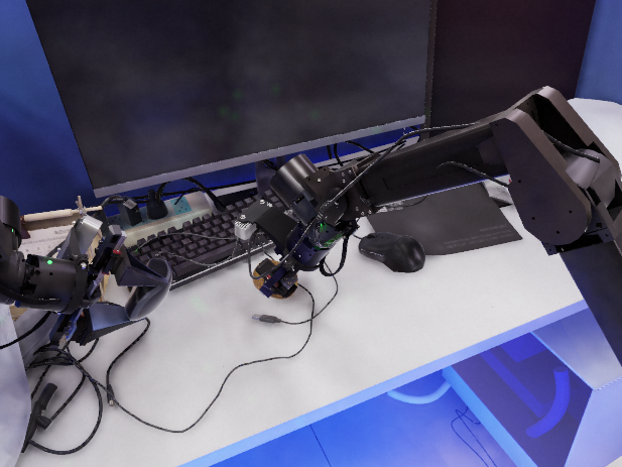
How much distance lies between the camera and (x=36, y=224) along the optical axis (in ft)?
2.664

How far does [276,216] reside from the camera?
76.4 cm

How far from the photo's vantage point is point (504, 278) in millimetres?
841

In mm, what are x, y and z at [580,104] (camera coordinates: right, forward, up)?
(521, 1031, 250)

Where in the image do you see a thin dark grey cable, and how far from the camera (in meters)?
[273,320], 0.791 meters

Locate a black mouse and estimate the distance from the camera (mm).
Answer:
(397, 258), 865 mm

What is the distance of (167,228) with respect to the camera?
1001 millimetres

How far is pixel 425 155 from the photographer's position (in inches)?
20.32

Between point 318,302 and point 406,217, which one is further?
point 406,217

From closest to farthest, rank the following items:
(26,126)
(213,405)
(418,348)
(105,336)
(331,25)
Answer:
(213,405), (418,348), (105,336), (331,25), (26,126)

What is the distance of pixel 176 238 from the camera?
0.933m

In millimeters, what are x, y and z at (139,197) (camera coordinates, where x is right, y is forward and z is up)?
(-342, 1080, 72)

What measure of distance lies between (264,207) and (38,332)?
367 millimetres

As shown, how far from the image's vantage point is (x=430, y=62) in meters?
1.009

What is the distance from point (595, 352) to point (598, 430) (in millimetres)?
179

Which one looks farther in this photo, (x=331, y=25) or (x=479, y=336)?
(x=331, y=25)

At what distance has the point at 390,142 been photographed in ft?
4.152

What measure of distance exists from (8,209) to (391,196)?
1.351 feet

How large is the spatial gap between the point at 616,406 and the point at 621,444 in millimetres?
203
